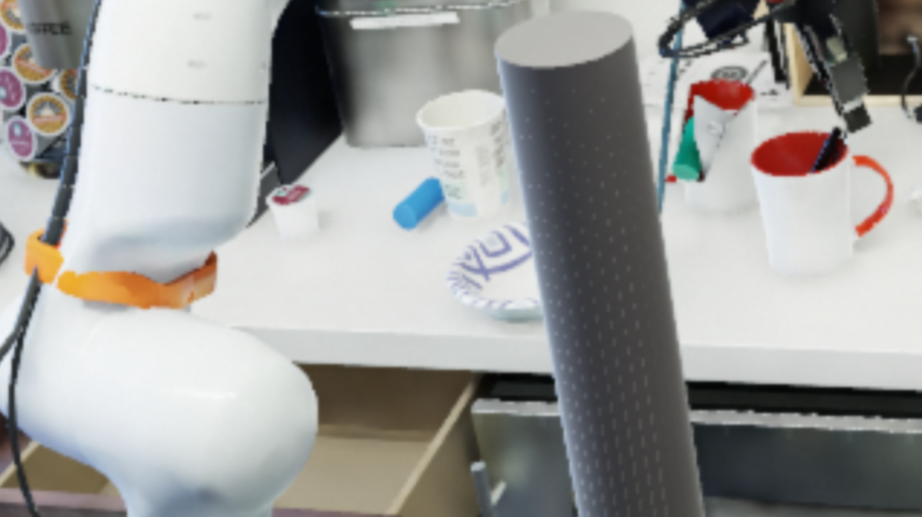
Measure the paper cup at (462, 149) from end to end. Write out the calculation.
Real size ≈ 13.3 cm
Endpoints: (459, 92), (467, 222)
Size in the image = sqrt((467 - 459)^2 + (222 - 92)^2) = 130 px
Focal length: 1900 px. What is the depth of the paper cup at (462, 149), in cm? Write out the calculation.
Depth = focal length * real size / size in the image = 1900 * 13.3 / 130 = 194.4 cm
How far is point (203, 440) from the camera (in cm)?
111.0
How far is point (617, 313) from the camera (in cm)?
53.5
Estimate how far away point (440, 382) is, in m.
1.847
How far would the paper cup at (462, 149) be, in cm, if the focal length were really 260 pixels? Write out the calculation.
Depth = focal length * real size / size in the image = 260 * 13.3 / 130 = 26.6 cm
